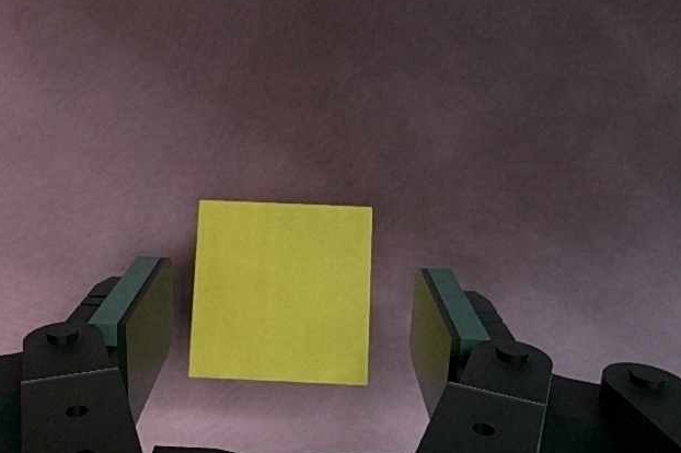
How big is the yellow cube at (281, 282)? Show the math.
Actual size ≈ 3.5 cm
Edges: (277, 380), (285, 203)
Size in the image = √((285 − 277)² + (380 − 203)²) = 177 px
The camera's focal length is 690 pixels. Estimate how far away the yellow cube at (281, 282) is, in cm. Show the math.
Distance from the camera = focal length × actual size ÷ size in the image = 690 × 3.5 ÷ 177 = 13.6 cm
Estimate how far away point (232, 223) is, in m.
0.14
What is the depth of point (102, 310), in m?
0.12
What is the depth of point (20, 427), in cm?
10.5
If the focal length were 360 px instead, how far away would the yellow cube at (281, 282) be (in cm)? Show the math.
Distance from the camera = focal length × actual size ÷ size in the image = 360 × 3.5 ÷ 177 = 7.1 cm
